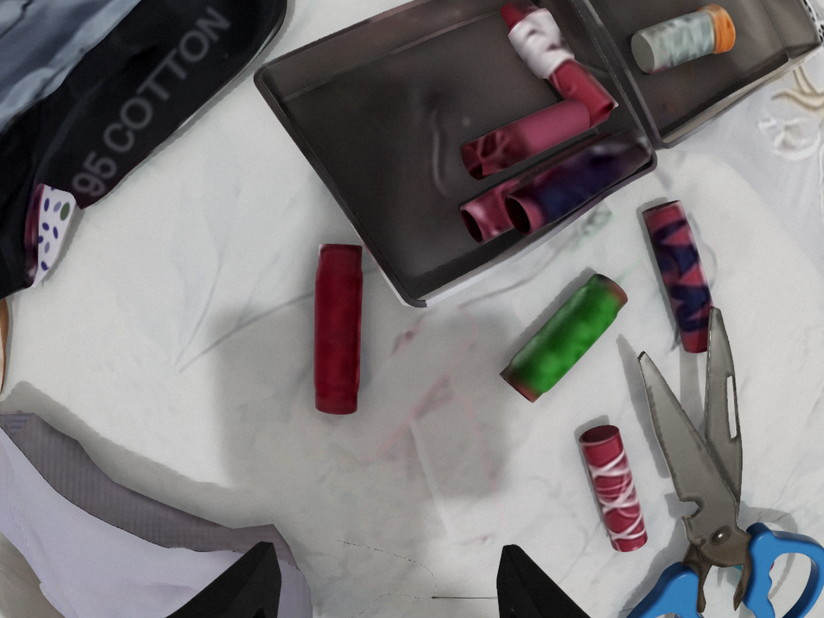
For alignment with the red thread spool at <335, 353>, the direction of travel is left.
Pointing the fingers straight at the garment at <33, 210> calls for a shift of 0.151 m left and 0.071 m up.
Distance from the claw tips to the dark blue spool at <534, 210> is estimated at 0.094 m.
